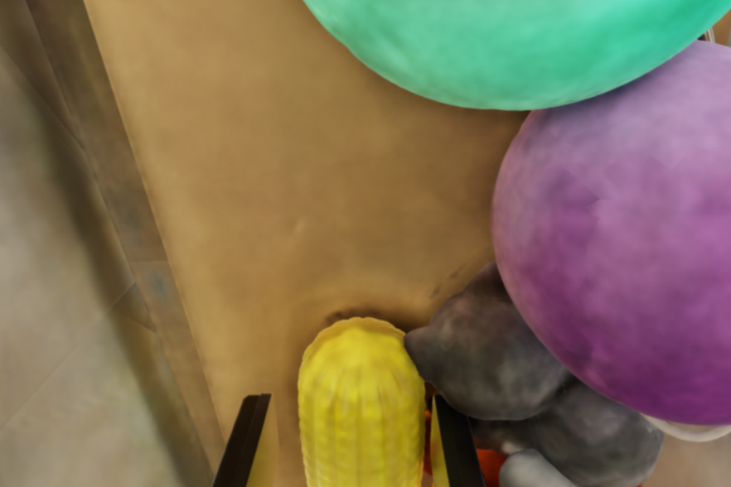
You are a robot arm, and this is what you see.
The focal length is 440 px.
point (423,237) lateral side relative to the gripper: right
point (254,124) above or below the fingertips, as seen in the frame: above
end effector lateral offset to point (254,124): left by 21mm
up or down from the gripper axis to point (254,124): up
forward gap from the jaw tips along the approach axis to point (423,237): 15mm
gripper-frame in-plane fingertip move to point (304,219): left by 12mm, then up by 54mm
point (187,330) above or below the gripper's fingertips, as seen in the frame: above
